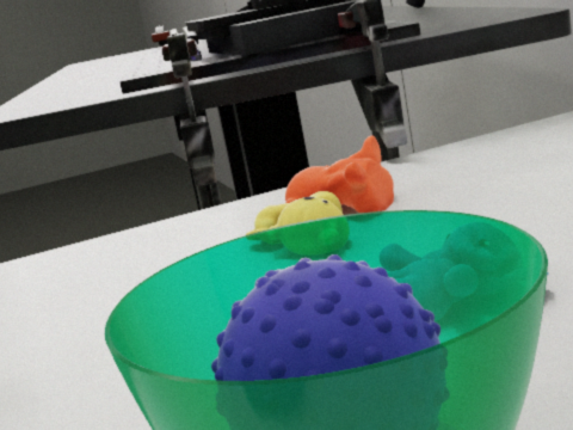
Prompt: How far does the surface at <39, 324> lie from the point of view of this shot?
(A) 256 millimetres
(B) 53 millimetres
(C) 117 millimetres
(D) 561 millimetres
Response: D

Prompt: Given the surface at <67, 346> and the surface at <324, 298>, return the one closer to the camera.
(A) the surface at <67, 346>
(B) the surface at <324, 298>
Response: B

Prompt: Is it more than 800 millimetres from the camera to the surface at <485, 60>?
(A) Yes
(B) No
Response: A

